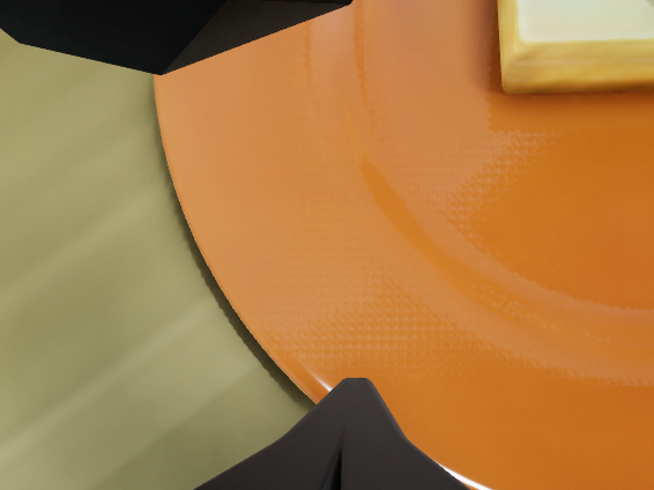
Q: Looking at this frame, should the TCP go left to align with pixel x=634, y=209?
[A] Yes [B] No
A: B
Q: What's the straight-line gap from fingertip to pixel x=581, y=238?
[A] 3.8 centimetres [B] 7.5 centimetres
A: B
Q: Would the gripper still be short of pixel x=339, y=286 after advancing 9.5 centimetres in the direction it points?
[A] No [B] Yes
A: A
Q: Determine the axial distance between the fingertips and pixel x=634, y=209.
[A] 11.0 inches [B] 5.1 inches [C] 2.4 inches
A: C
